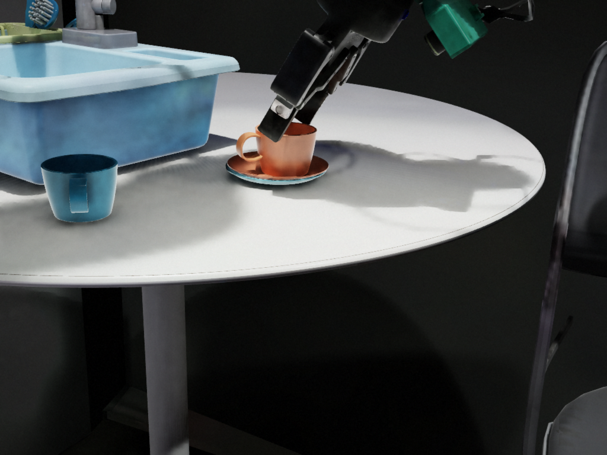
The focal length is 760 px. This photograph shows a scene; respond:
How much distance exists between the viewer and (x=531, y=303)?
5.122 feet

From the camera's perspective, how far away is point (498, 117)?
4.886 ft

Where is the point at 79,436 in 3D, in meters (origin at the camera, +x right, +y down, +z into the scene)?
(-0.608, 0.567, 2.062)

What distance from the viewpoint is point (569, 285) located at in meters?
1.510

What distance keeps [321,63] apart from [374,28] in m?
0.060

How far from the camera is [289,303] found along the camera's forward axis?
1884 mm

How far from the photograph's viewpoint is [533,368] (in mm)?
829

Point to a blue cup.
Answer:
(73, 189)

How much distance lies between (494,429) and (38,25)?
127.1 centimetres

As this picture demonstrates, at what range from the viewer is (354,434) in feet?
6.218

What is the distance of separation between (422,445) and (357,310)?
357 millimetres

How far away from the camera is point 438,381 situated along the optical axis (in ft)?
5.666

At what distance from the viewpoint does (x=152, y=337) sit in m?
0.998

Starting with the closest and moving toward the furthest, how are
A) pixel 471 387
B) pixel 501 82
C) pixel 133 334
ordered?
pixel 501 82
pixel 471 387
pixel 133 334

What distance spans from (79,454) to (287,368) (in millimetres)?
608

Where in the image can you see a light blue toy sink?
(109,57)

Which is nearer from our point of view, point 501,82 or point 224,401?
point 501,82

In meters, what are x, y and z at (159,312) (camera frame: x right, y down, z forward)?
(-0.186, 0.110, 0.983)

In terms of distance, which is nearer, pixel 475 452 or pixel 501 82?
pixel 501 82

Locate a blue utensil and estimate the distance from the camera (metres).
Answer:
(48, 12), 0.931 metres
